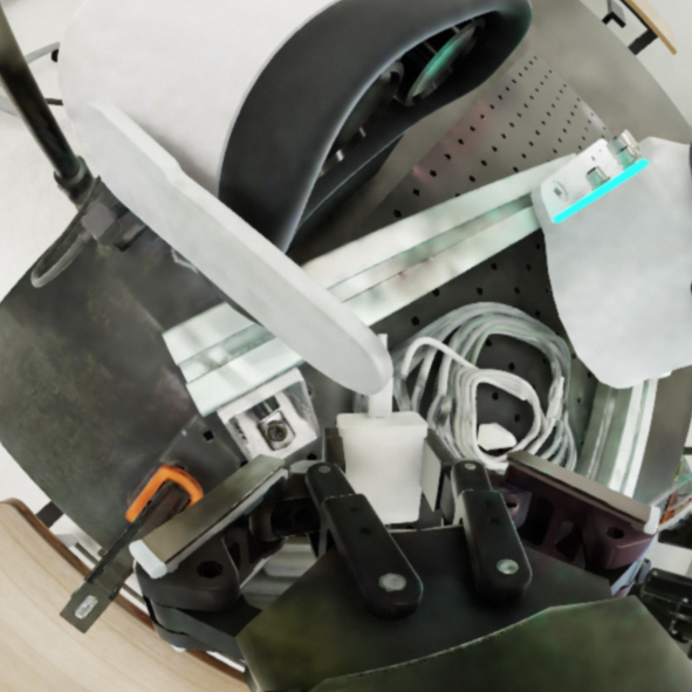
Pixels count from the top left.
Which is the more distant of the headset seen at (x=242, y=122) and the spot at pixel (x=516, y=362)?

It's the spot at pixel (x=516, y=362).

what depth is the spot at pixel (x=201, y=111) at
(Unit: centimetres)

Roughly 6 cm.

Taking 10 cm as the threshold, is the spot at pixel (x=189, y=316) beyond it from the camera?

yes

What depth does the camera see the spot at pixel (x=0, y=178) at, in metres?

It's about 0.75 m away.

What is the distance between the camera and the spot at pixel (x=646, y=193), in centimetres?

About 14 cm from the camera.

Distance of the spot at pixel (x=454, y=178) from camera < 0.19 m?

no

